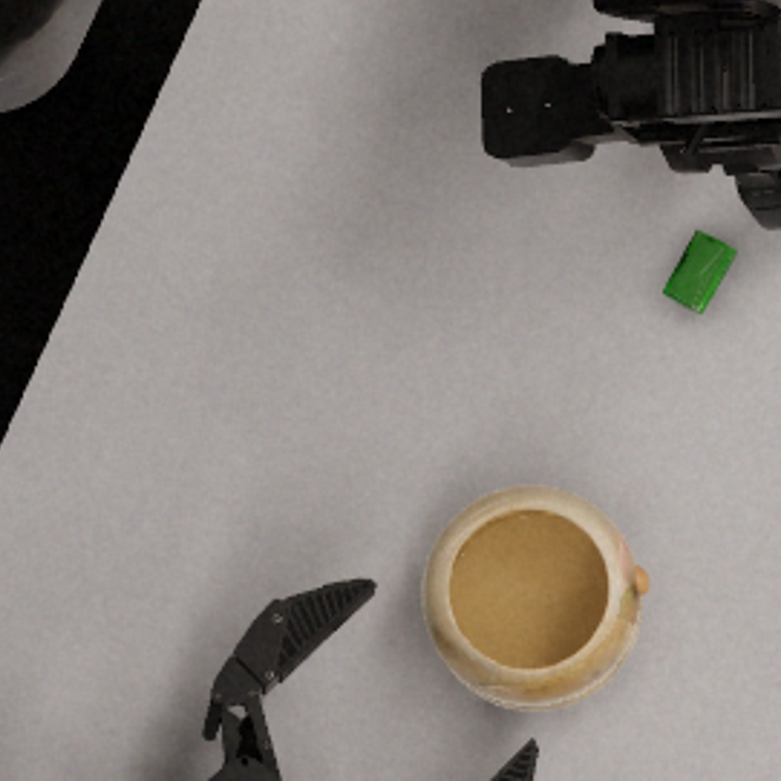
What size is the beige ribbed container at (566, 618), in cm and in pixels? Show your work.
True span ≈ 11.6 cm
Edges: (452, 517), (613, 678)
Apparent span = √((613 - 452)² + (678 - 517)²) = 228 px
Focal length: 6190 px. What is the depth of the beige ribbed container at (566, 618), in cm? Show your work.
Distance = focal length · true span / apparent span = 6190 · 11.6 / 228 = 314.9 cm
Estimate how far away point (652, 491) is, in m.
3.145
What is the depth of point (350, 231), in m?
3.166
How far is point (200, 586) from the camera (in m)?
3.134
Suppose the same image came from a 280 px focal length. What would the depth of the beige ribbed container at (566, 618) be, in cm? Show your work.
Distance = focal length · true span / apparent span = 280 · 11.6 / 228 = 14.2 cm
